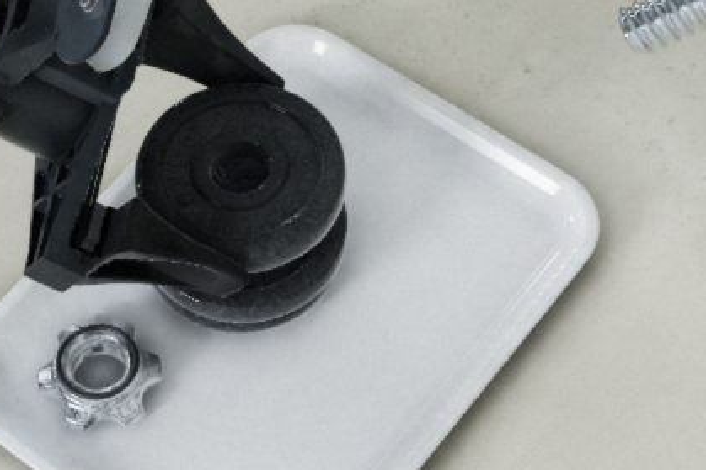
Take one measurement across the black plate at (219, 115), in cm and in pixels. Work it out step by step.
Actual size ≈ 9.3 cm
Edge pixels: (160, 117), (335, 220)
Size in pixels = √((335 - 160)² + (220 - 117)²) = 203 px
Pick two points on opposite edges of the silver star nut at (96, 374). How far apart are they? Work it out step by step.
Actual size ≈ 5.5 cm
Edge pixels: (38, 382), (161, 367)
Size in pixels = √((161 - 38)² + (382 - 367)²) = 124 px
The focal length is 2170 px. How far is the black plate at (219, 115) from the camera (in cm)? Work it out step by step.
Depth = focal length × actual size / size in pixels = 2170 × 9.3 / 203 = 99.4 cm
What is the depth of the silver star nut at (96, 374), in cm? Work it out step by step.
Depth = focal length × actual size / size in pixels = 2170 × 5.5 / 124 = 96.2 cm
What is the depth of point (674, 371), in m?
0.957
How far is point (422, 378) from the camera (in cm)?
95.8
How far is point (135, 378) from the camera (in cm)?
94.8
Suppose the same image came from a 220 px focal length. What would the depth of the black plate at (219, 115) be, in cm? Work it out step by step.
Depth = focal length × actual size / size in pixels = 220 × 9.3 / 203 = 10.1 cm
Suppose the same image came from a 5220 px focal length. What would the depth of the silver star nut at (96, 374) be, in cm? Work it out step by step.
Depth = focal length × actual size / size in pixels = 5220 × 5.5 / 124 = 231.5 cm
